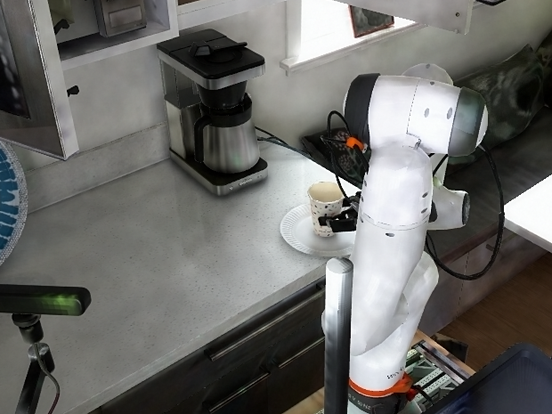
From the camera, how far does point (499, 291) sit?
110.90 inches

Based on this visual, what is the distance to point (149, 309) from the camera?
4.804 ft

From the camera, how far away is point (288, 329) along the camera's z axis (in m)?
1.635

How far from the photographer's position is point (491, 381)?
4.069 ft

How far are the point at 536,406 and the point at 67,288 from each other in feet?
2.692

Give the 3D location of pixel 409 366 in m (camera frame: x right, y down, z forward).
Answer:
(0.292, 0.347, 1.482)

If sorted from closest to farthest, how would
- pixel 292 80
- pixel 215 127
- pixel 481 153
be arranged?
1. pixel 215 127
2. pixel 292 80
3. pixel 481 153

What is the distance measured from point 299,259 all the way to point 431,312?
0.981 meters

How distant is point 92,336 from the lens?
140.4 centimetres

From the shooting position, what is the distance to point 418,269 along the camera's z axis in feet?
3.828

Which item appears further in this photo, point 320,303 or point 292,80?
point 292,80

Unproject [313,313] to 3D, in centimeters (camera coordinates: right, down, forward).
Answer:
(9.3, 26.2, 167.6)

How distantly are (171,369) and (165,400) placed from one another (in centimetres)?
8.0

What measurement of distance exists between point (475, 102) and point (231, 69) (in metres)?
0.772

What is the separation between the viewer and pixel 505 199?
2440 mm

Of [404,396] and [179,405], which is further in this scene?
[179,405]

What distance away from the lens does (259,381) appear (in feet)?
5.227
